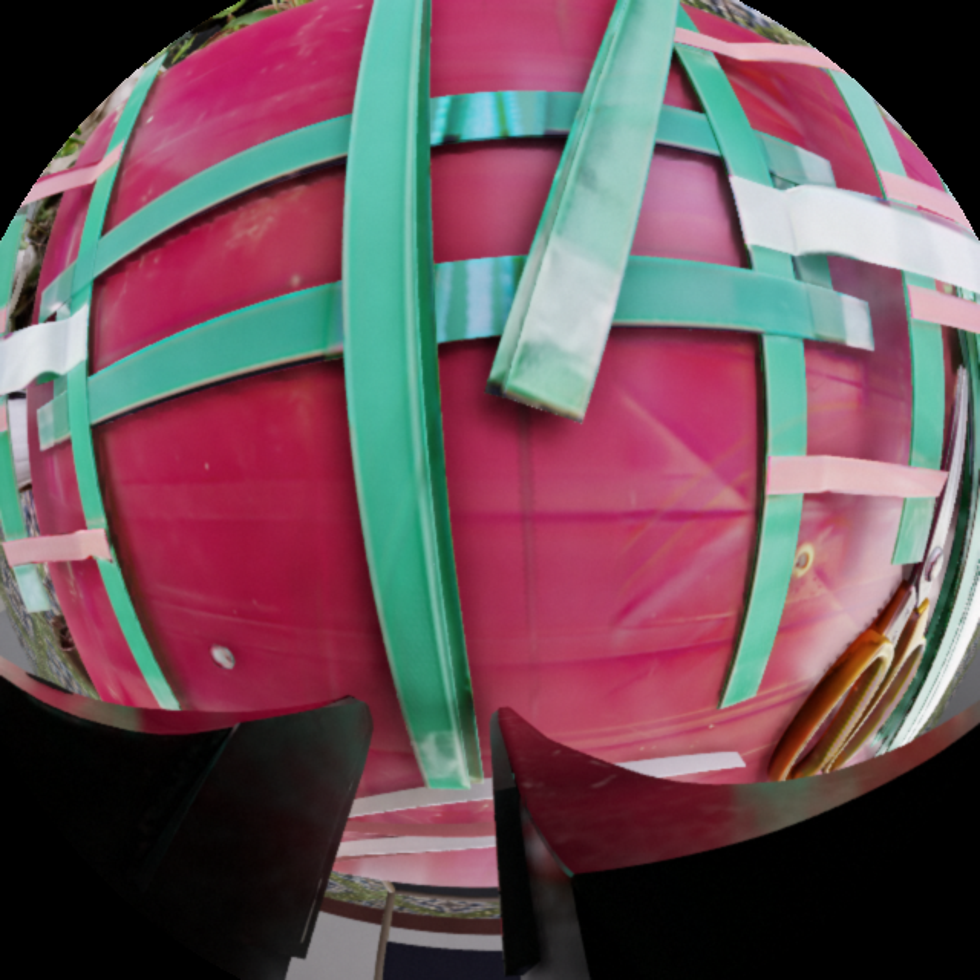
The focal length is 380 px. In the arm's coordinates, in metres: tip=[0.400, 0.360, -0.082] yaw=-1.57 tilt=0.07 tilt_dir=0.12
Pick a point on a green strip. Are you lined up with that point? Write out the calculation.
Green strip: pixel (458, 656)
Where the gripper would land: (425, 691)
Offset right in the image ≈ 0.008 m
Offset up in the image ≈ 0.010 m
Image right, in the arm's axes = (cos(yaw), sin(yaw)) = (cos(-1.57), sin(-1.57)) = (0.001, -1.000)
Image up, in the arm's axes = (-sin(yaw), cos(yaw)) = (1.000, 0.001)
Move = offset right × image right + offset up × image up = 0.008 × (0.001, -1.000) + 0.010 × (1.000, 0.001) = (0.010, -0.008) m
Target = tip + move = (0.400, 0.360) + (0.010, -0.008) = (0.410, 0.352) m
Length of the move = √(0.010² + (-0.008)²) = 0.013 m
Lined up (within 0.02 m)? 0.013 < 0.02, so yes
